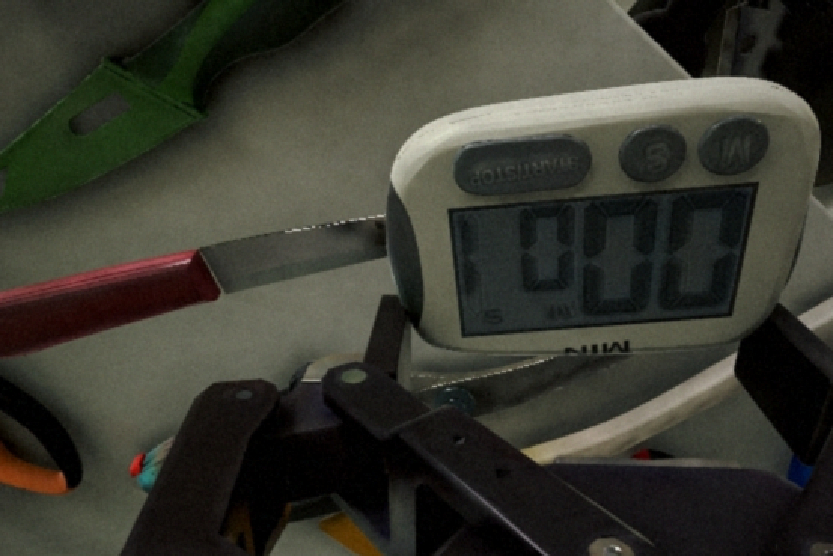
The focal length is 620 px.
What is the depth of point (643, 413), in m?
0.253
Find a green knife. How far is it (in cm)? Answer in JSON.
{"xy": [176, 68], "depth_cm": 18.3}
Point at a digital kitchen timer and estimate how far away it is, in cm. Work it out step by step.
Pixel: (601, 228)
Edges: (385, 238), (808, 205)
Apparent size = sqrt((808 - 385)**2 + (238 - 205)**2) = 424 px
Physical size ~ 8.7 cm
Distance = focal length * physical size / apparent size = 620 * 8.7 / 424 = 12.7 cm
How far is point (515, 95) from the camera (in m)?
0.197
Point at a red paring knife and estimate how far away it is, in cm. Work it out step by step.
Pixel: (59, 320)
Edges: (168, 254), (180, 308)
Apparent size = sqrt((180 - 168)**2 + (308 - 254)**2) = 55 px
Physical size ~ 1.4 cm
Distance = focal length * physical size / apparent size = 620 * 1.4 / 55 = 15.8 cm
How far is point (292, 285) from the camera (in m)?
0.238
